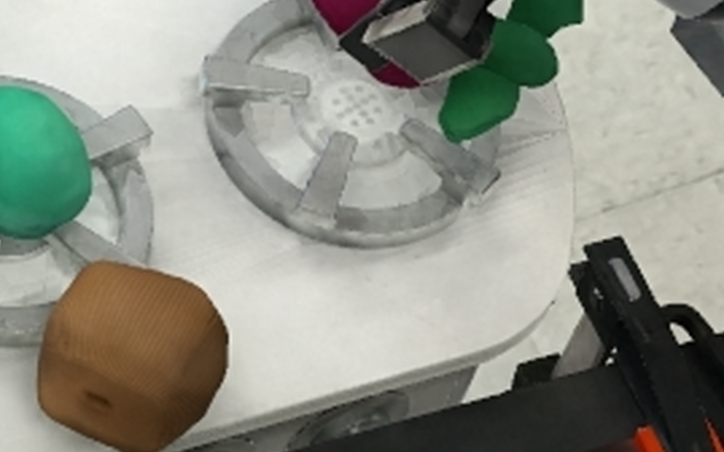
Is the surface at (510, 297) less than 5 m from the camera?
A. Yes
B. No
Answer: A
Next, the distance between the surface at (534, 197) and the green ball seen at (47, 170).
A. 0.06 m
B. 0.12 m
C. 0.49 m
D. 0.24 m
Answer: D
How far does the camera sit from the surface at (125, 265)?
A. 2.02 m
B. 0.95 m
C. 4.31 m
Answer: A
